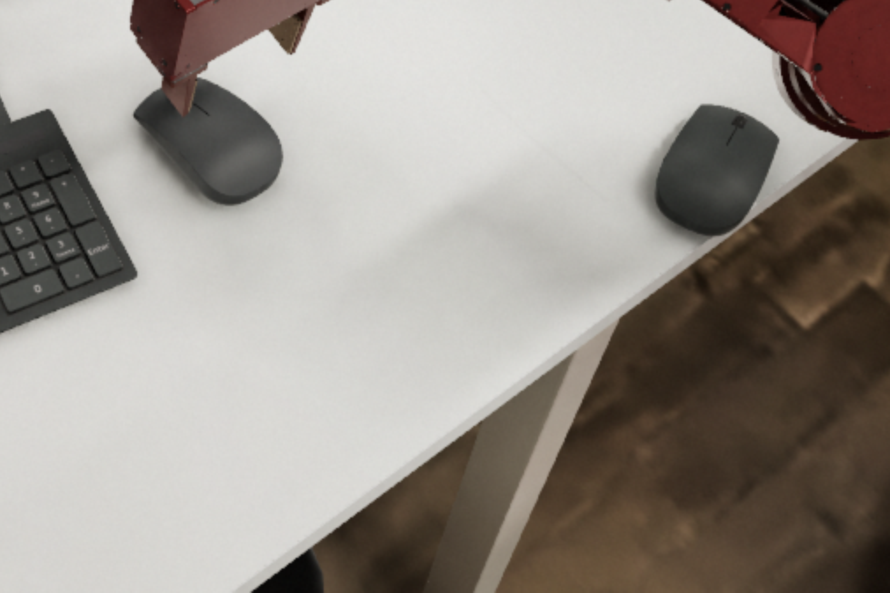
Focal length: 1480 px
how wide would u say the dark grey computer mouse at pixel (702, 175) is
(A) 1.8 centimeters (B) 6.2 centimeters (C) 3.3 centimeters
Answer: B
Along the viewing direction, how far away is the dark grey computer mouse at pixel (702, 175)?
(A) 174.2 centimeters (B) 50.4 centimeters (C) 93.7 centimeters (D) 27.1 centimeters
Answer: C
